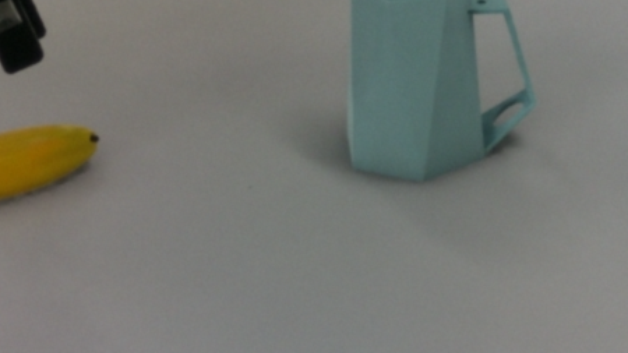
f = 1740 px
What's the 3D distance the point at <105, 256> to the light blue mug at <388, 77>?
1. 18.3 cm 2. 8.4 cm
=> 1
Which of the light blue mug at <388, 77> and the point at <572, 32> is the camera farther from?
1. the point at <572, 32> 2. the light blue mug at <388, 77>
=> 1
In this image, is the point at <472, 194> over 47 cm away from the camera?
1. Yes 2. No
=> 1
